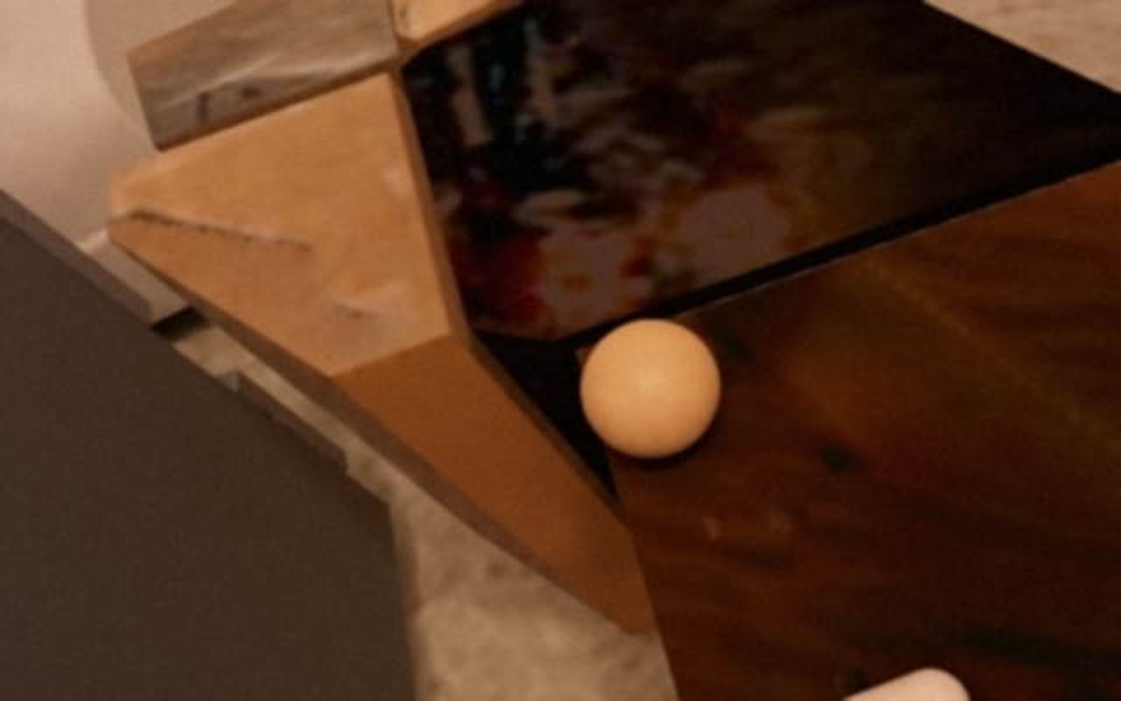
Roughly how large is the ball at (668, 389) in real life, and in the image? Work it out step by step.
Actual size ≈ 4.7 cm
Endpoints: (581, 389), (719, 389)
Size in the image = 719 - 581 = 138 px
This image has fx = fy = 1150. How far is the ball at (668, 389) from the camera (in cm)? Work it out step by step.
Depth = focal length · actual size / size in the image = 1150 · 4.7 / 138 = 39.2 cm
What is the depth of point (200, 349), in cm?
113.7
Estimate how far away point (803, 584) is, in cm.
37.3
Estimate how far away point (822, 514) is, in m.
0.381
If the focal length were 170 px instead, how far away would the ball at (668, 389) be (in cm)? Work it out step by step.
Depth = focal length · actual size / size in the image = 170 · 4.7 / 138 = 5.8 cm
